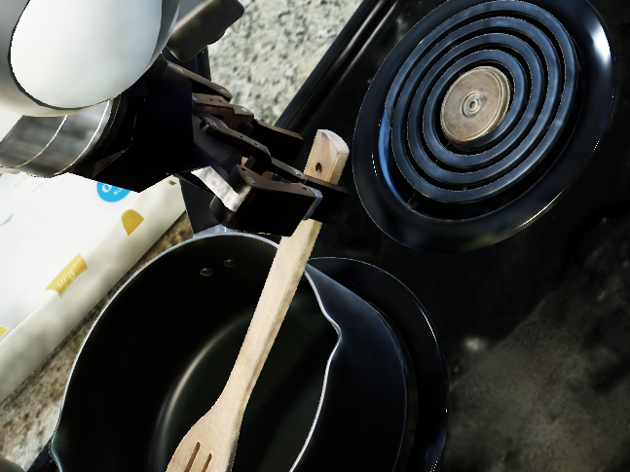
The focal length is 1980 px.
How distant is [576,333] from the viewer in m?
1.155

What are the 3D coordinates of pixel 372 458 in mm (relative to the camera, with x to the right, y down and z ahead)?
(33, 129, 1145)

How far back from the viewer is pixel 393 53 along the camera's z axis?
1325 mm

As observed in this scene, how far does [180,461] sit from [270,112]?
31.6cm

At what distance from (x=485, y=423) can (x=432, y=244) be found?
13.1 centimetres

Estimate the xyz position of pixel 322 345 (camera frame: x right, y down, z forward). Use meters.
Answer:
(0.005, 0.069, 1.241)

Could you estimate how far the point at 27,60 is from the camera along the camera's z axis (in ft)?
2.684

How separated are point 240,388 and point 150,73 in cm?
25.8

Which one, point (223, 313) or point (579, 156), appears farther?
point (223, 313)

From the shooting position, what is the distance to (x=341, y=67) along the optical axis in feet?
4.428

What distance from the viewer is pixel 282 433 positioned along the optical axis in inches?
48.53

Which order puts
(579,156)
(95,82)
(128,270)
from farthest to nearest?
(128,270) > (579,156) > (95,82)

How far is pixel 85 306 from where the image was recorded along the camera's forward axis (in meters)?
1.475

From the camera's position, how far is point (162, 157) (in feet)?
3.329

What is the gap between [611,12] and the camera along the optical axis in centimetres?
123.3

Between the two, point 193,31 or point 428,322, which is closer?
point 193,31

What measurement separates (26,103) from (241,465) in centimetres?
45.6
